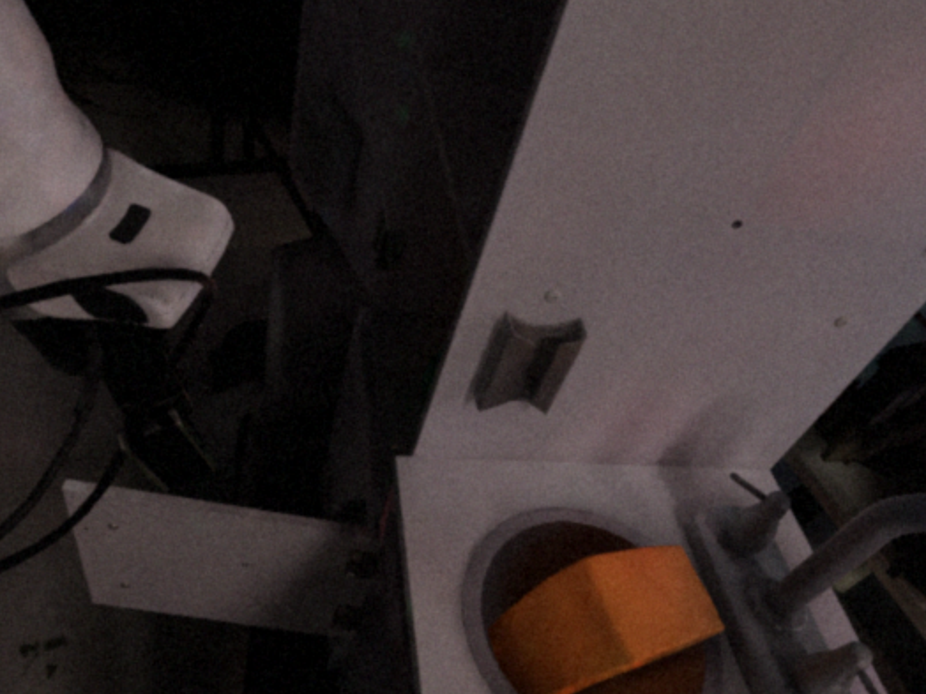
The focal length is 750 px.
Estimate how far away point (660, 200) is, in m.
0.379
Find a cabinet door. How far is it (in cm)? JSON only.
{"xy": [195, 576], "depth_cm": 63.2}
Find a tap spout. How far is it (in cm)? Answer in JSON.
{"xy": [840, 546], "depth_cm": 41.6}
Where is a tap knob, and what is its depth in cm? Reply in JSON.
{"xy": [750, 523], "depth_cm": 48.6}
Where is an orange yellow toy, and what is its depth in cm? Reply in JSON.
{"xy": [658, 585], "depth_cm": 42.8}
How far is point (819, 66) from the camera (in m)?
0.335
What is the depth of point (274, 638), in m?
0.842
